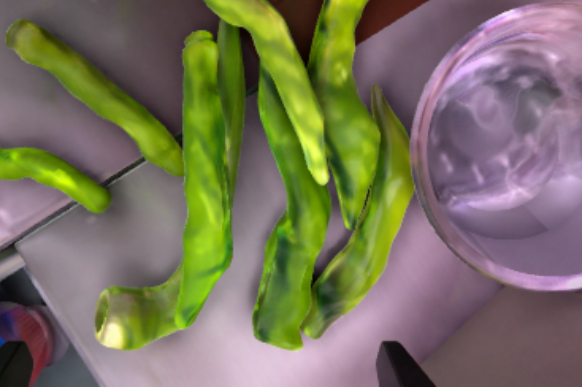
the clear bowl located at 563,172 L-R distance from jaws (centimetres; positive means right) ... +26.7
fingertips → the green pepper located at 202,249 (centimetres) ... 18.6
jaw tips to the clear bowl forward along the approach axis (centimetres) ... 22.2
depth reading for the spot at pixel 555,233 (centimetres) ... 32.8
